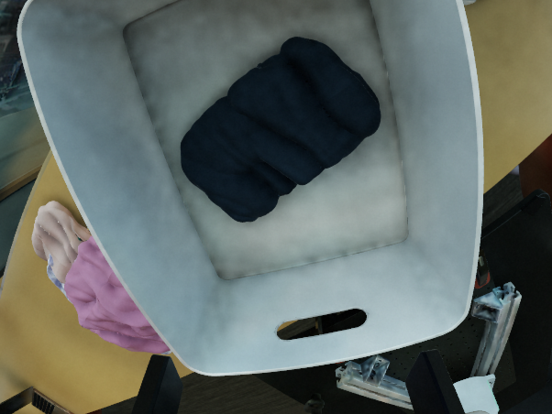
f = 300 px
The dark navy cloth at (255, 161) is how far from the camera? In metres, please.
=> The camera is 0.297 metres from the dark navy cloth at (255, 161).
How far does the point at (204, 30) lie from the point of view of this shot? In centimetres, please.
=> About 27.2 centimetres from the camera.
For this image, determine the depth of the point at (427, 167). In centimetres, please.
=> Its depth is about 25.5 centimetres.
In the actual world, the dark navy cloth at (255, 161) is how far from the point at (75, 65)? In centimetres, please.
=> My estimate is 19.7 centimetres.
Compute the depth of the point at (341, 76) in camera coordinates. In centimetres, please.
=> It's 24.8 centimetres away.
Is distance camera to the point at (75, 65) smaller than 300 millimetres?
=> yes
